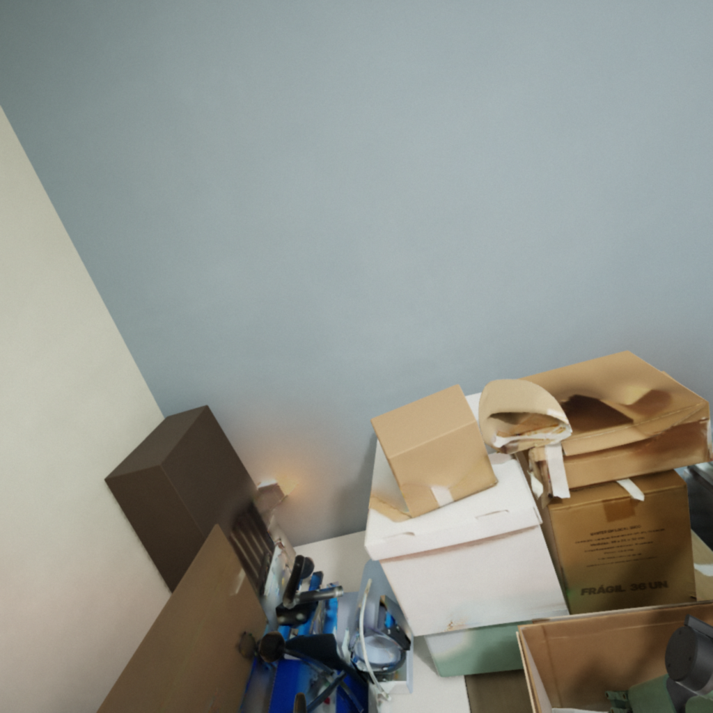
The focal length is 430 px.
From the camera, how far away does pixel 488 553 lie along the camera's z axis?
703 mm

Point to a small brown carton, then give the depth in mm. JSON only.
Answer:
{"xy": [447, 437], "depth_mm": 688}

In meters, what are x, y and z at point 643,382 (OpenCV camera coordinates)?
(0.524, 0.048, 0.789)

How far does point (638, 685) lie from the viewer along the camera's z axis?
598mm

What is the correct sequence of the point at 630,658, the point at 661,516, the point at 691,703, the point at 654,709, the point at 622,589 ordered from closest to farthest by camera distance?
1. the point at 691,703
2. the point at 654,709
3. the point at 630,658
4. the point at 661,516
5. the point at 622,589

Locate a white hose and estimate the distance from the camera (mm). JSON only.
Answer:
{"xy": [361, 611], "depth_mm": 829}

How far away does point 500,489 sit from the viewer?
2.326 ft

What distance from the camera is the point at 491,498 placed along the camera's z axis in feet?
2.286

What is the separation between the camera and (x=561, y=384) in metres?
0.883

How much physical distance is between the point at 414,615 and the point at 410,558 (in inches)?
5.11

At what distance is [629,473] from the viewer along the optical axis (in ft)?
2.411

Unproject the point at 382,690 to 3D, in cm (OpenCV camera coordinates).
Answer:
(4.9, 62.6, 81.1)

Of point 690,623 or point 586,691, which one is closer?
point 690,623

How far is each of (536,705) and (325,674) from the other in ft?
1.308

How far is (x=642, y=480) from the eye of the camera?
0.730 m

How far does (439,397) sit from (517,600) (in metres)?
0.363

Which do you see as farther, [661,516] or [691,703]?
[661,516]

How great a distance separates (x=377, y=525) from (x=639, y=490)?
1.430ft

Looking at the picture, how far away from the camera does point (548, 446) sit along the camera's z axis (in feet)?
2.356

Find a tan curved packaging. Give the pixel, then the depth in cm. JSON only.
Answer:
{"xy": [521, 417], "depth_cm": 75.6}
